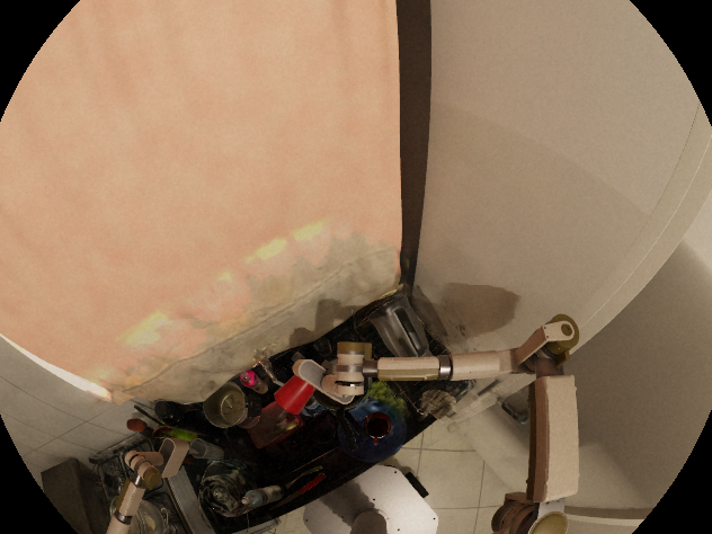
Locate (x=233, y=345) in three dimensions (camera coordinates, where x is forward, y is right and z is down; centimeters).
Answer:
(73.0, -37.6, 24.1)

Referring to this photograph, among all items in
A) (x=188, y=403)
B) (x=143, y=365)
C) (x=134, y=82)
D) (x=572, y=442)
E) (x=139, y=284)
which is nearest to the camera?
(x=134, y=82)

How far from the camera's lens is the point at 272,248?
62.7cm

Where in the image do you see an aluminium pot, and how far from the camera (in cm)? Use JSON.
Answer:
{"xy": [250, 402], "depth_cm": 74.3}

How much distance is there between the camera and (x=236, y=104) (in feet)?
1.13

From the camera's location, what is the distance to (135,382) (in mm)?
549

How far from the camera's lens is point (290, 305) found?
78.6cm

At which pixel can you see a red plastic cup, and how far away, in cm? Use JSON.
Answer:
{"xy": [296, 397], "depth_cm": 66.4}

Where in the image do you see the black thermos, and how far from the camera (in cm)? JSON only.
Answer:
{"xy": [179, 412], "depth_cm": 64.7}

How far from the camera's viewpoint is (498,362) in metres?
0.42

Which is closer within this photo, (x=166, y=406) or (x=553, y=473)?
(x=553, y=473)

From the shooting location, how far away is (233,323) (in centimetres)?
69.6

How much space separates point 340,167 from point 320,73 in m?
0.22

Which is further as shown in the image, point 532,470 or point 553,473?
point 532,470

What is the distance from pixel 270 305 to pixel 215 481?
644 millimetres

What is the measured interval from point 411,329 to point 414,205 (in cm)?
37.3

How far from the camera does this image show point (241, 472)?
0.67 metres

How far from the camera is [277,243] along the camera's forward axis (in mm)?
628

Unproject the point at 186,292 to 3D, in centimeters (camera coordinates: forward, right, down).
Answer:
(53.8, -40.3, 6.0)

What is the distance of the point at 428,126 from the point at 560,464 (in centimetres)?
69.7
